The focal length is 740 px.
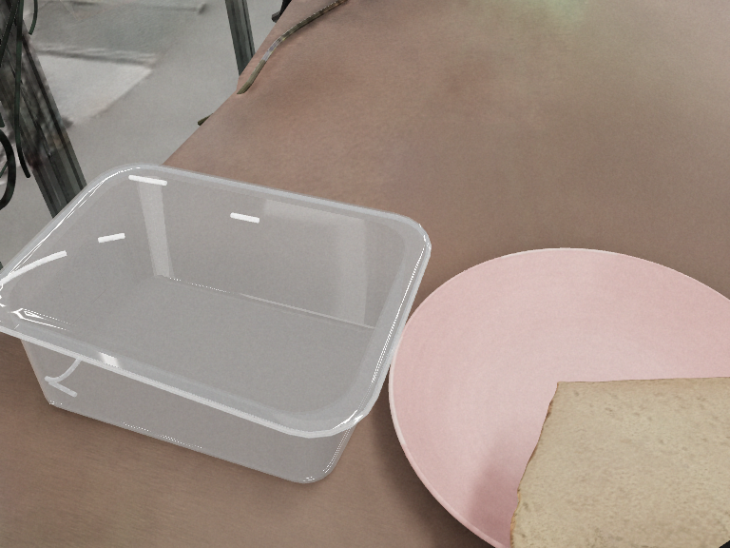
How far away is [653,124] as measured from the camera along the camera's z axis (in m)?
0.580

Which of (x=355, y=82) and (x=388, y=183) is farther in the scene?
(x=355, y=82)

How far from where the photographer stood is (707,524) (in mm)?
218

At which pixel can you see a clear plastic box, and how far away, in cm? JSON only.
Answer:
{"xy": [154, 413], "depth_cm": 36.5}

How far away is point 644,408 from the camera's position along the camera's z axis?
0.928ft

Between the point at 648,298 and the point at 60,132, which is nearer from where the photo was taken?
the point at 648,298

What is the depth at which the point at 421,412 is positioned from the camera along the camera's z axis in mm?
374

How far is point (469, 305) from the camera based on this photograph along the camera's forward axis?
425mm

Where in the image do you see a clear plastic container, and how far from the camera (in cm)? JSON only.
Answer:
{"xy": [214, 283], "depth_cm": 37.5}

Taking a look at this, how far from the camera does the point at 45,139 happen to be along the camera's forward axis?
1.280m

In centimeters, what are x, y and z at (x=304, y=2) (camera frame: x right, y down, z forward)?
(-6.4, -28.8, 78.1)

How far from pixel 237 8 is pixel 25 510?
162.9 centimetres

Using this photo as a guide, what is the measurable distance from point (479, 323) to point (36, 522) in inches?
9.95

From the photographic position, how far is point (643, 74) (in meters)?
0.636

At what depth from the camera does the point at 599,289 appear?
17.06 inches

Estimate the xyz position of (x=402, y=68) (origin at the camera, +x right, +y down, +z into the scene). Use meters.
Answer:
(0.034, -0.187, 0.667)

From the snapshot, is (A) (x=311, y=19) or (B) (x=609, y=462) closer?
(B) (x=609, y=462)

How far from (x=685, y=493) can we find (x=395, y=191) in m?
0.337

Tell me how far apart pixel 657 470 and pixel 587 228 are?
0.269 meters
